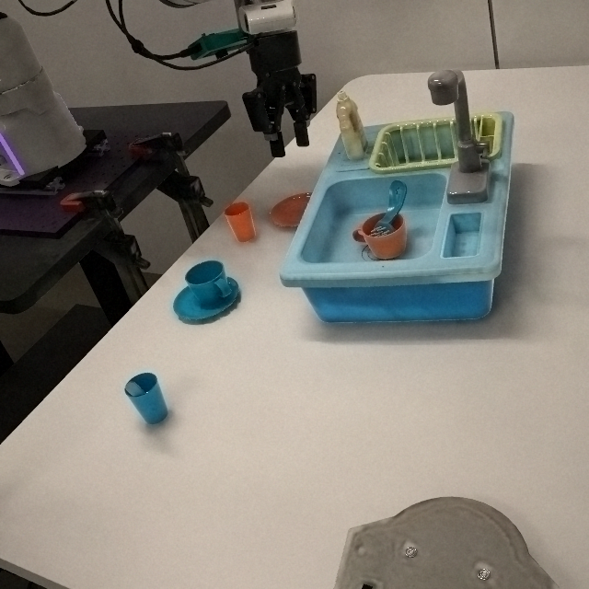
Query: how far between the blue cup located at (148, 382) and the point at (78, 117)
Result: approx. 81.8cm
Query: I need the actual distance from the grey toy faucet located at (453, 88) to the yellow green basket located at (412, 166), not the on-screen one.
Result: approx. 24.8cm
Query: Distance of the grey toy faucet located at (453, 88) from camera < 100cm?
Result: yes
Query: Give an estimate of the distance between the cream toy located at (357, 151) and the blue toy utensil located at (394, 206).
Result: approx. 13.2cm
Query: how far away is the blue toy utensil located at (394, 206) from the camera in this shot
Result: approx. 102.5cm
